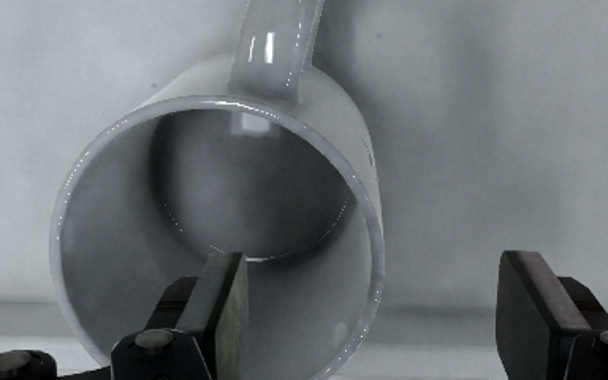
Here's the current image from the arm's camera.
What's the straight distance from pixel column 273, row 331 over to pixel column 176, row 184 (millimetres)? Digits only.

70

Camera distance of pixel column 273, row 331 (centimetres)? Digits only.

24

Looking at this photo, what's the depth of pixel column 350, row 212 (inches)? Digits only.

11

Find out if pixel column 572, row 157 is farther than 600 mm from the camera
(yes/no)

no

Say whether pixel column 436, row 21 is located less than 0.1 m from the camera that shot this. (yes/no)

no

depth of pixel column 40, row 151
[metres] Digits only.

0.29

